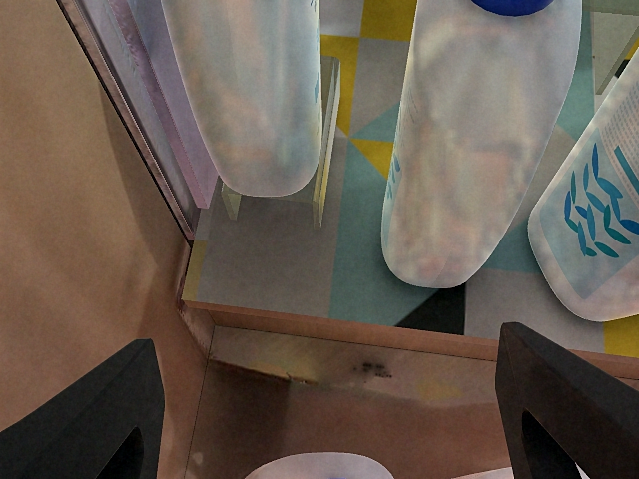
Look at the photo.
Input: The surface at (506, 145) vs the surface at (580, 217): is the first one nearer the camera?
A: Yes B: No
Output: A: Yes
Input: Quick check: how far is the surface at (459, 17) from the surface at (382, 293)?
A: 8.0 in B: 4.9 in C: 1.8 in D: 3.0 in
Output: A: 8.0 in
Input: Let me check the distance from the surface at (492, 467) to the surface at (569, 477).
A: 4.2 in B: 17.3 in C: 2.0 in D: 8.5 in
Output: B: 17.3 in
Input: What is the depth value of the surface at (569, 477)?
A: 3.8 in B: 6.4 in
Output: A: 3.8 in
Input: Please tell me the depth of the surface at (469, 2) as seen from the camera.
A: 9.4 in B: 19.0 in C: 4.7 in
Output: A: 9.4 in
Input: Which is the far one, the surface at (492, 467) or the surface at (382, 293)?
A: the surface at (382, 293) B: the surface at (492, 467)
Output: B: the surface at (492, 467)
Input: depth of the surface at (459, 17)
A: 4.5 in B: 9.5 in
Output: B: 9.5 in
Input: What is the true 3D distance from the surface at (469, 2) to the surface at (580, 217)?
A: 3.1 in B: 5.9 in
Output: B: 5.9 in
